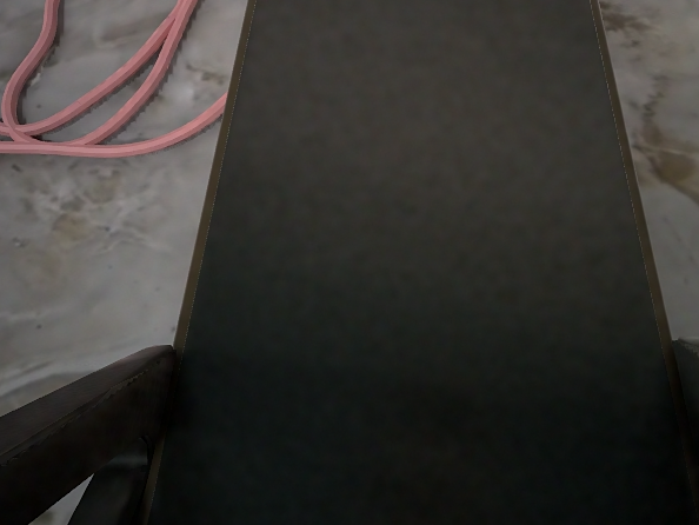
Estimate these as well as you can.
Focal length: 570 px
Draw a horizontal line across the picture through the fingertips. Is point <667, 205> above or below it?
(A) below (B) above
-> (B) above
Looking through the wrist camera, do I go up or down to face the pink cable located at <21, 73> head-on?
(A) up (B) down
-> (A) up
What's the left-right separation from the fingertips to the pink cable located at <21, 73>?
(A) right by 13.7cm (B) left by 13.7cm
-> (B) left by 13.7cm
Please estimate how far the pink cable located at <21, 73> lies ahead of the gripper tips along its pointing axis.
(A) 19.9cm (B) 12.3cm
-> (B) 12.3cm
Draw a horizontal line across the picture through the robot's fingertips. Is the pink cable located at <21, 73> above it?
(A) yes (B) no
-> (A) yes
